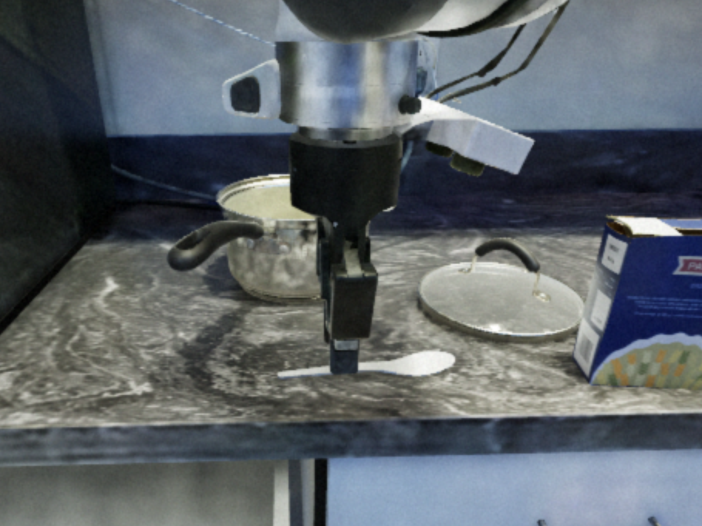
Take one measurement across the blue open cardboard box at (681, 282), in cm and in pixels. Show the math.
Real size ~ 13.6 cm
Opposite edges: (677, 388), (685, 219)
Size in the image = sqrt((685 - 677)**2 + (388 - 219)**2) = 169 px
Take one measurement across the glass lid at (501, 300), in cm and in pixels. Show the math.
Real size ~ 10.0 cm
Opposite edges: (470, 336), (537, 260)
Size in the image = sqrt((537 - 470)**2 + (336 - 260)**2) = 101 px
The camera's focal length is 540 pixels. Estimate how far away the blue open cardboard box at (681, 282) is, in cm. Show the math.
Distance from the camera = focal length * real size / size in the image = 540 * 13.6 / 169 = 43.5 cm
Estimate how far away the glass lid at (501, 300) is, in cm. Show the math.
Distance from the camera = focal length * real size / size in the image = 540 * 10.0 / 101 = 53.5 cm
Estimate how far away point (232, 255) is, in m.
0.581
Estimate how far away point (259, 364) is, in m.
0.474
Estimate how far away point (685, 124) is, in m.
0.900
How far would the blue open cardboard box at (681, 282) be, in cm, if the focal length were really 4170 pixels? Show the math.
Distance from the camera = focal length * real size / size in the image = 4170 * 13.6 / 169 = 335.6 cm
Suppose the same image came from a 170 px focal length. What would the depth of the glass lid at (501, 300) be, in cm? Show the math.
Distance from the camera = focal length * real size / size in the image = 170 * 10.0 / 101 = 16.8 cm
